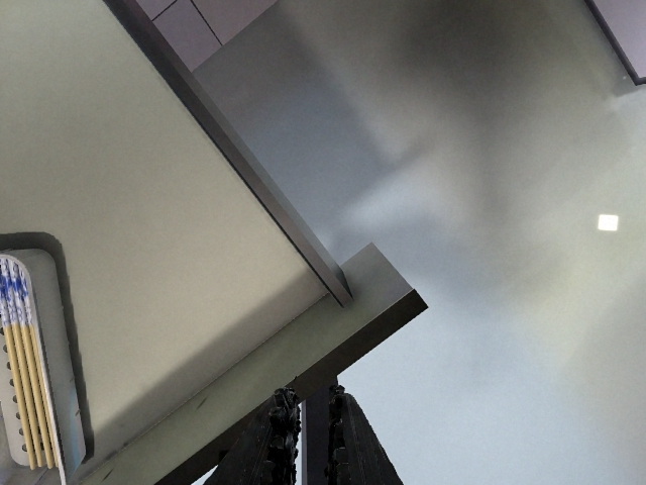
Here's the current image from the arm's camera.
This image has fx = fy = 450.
Q1. Given the surface at <234, 33> and the chopstick seen at <20, 299>, return the one farther from the camera.
A1. surface at <234, 33>

Q2. Now find how far the chopstick seen at <20, 299> is from the surface at <203, 28>. Answer in mm. Number only.
A2. 591

Q3. Camera-to-surface at <19, 294> range (mm)? Number only.
A3. 474

Q4. need distance the surface at <227, 277> to the surface at <19, 294>
Answer in mm. Number only.
A4. 214

Q5. How far off is the surface at <311, 283> from whoever took this picture (mm)? Number only.
A5. 500

